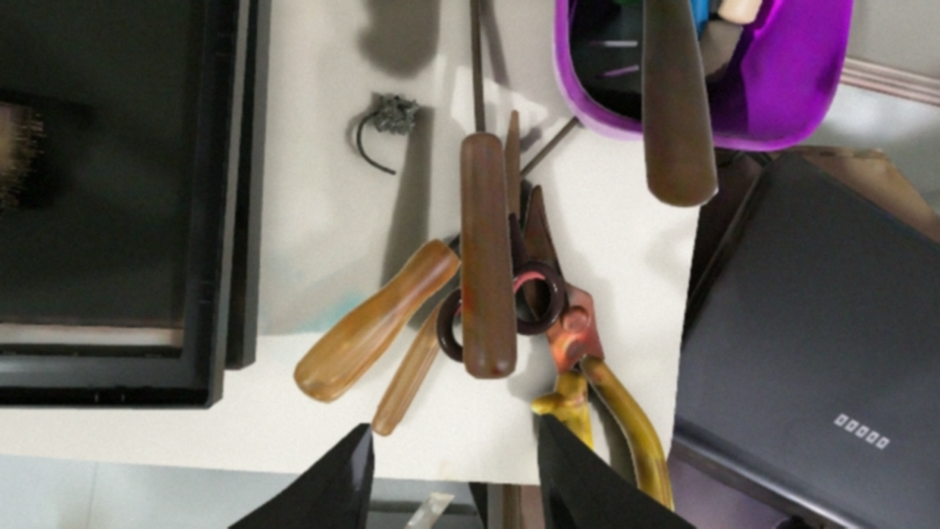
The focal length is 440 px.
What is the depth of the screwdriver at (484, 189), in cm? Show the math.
Actual size ≈ 2.3 cm
Endpoints: (459, 189), (506, 189)
Apparent size = 506 − 459 = 47 px
Distance = focal length × actual size ÷ apparent size = 440 × 2.3 ÷ 47 = 21.5 cm
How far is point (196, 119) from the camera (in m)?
0.17
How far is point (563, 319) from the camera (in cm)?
23.6
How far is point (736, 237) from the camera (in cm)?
31.1
